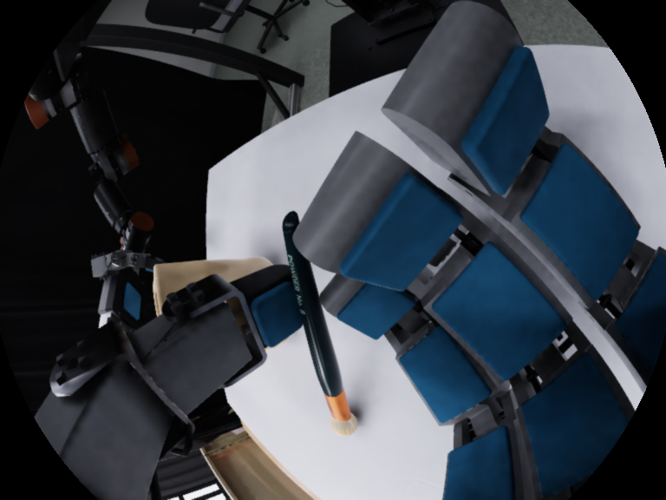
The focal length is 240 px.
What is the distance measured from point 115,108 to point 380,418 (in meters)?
1.367

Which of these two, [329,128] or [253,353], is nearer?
[253,353]

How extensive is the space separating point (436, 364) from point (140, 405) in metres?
0.096

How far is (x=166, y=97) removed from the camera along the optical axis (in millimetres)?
797

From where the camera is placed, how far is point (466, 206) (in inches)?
3.97

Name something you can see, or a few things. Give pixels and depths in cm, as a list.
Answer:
- makeup brush [335, 396]: 11.6 cm

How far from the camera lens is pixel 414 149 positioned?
117 mm

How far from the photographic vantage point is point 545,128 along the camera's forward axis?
3.4 cm

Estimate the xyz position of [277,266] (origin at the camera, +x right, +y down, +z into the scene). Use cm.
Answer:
(-2.2, 0.6, 9.4)

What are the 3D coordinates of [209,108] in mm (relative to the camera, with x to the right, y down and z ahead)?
(-668, -762, 997)

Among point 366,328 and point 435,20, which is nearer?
point 366,328

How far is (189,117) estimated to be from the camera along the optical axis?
0.923m

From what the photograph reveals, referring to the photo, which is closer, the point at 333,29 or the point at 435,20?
the point at 435,20

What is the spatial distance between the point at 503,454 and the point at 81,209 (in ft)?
4.226

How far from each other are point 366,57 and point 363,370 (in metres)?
0.668

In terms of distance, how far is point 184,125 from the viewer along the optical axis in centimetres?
91.3

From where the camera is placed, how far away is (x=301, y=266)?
78mm

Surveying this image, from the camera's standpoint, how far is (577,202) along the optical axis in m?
0.030
